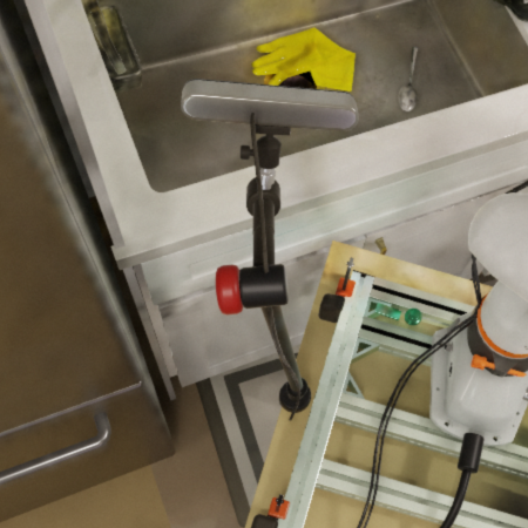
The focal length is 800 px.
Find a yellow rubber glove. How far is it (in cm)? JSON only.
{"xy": [309, 58], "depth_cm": 163.0}
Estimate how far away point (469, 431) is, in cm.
126.7
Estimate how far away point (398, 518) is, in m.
1.261
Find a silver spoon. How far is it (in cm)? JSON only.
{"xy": [407, 101], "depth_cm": 161.5}
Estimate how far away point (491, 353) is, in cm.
118.5
